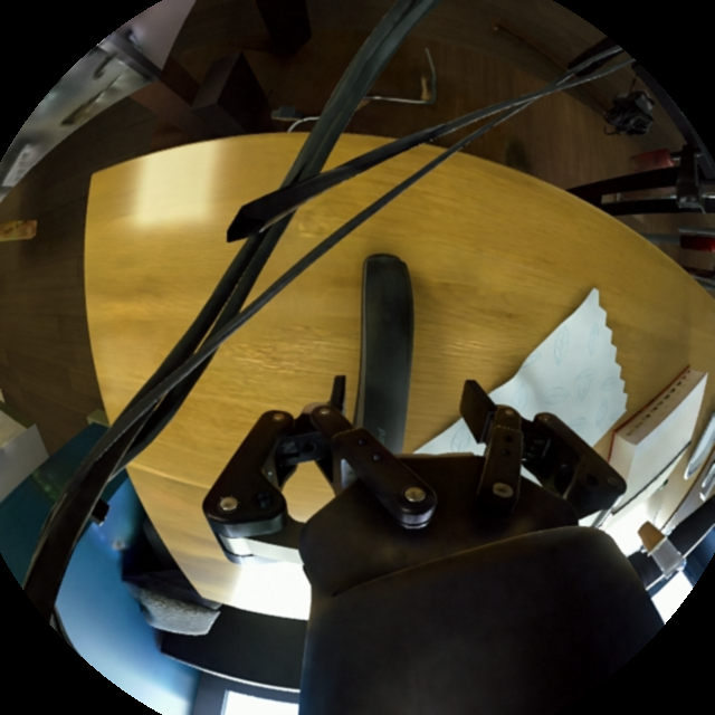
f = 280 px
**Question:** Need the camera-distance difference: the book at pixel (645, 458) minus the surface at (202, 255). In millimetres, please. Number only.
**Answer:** 34

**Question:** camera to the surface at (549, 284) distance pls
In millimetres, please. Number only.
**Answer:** 196

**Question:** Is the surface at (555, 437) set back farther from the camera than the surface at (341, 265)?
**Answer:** no

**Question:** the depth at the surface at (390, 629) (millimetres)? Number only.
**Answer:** 25

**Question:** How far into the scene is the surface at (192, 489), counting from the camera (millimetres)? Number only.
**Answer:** 264

